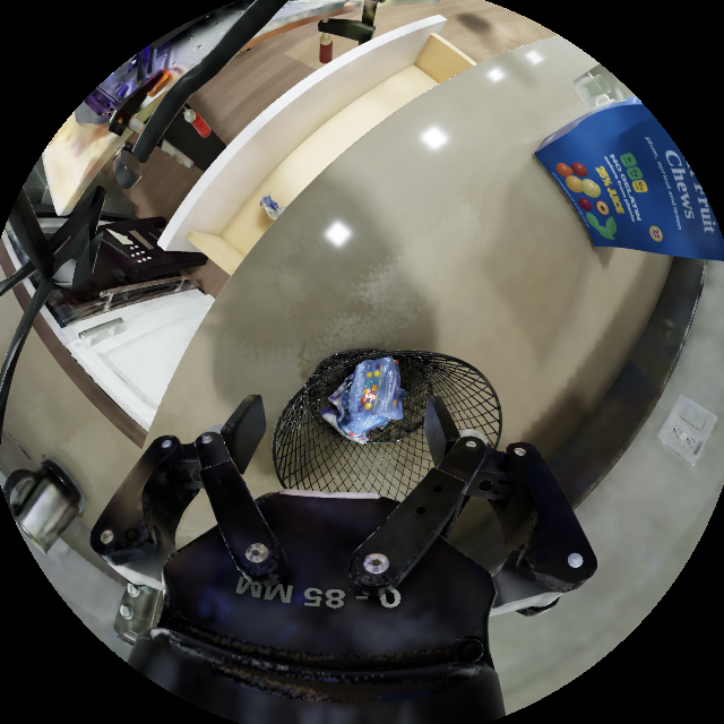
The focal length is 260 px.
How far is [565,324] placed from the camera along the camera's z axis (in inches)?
12.05

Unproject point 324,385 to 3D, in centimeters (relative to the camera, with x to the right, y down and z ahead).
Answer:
(-4.3, 2.6, 29.4)

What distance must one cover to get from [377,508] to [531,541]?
44 mm

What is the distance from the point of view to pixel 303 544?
0.175 ft

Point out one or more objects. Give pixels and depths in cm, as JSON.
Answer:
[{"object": "blue pack", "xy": [373, 393], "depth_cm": 27.0}, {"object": "black wire basket", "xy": [375, 354], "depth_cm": 17.5}]

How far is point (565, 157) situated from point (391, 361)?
33.7cm

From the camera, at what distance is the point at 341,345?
0.921 ft

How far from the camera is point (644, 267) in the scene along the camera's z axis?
0.290 metres

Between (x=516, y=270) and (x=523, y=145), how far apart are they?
0.180 metres

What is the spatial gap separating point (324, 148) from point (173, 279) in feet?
2.376

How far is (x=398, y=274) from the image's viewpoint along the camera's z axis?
0.857 feet

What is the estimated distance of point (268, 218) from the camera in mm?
374

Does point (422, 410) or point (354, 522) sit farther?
point (422, 410)

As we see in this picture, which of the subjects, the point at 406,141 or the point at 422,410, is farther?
the point at 422,410

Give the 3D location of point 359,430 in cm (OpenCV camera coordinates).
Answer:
(-0.3, 7.4, 28.0)

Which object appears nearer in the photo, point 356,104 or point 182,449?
point 182,449

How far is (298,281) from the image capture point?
0.252 meters

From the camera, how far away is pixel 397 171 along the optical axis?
0.729ft
